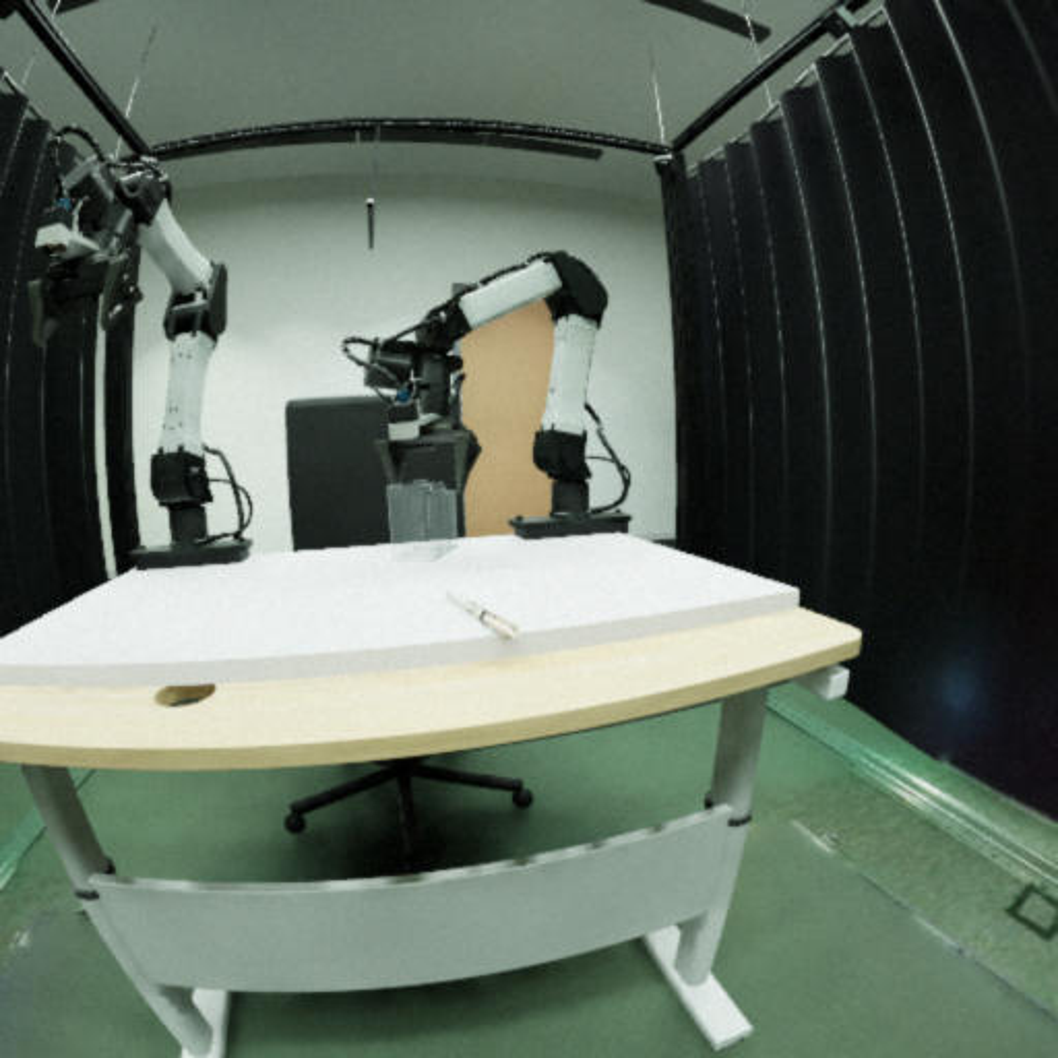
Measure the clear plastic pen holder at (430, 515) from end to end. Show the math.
Real span ≈ 10.7 cm
Endpoints: (421, 479), (421, 561)
Span in pixels = 561 - 479 = 82 px
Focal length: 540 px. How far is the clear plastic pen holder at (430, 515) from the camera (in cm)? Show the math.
Distance from the camera = focal length · real span / span in pixels = 540 · 10.7 / 82 = 70.5 cm
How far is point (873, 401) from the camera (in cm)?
130.6
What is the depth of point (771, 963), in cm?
61.1
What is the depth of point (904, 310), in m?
1.142
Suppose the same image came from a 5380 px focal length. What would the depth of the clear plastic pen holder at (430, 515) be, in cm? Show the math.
Distance from the camera = focal length · real span / span in pixels = 5380 · 10.7 / 82 = 702.0 cm
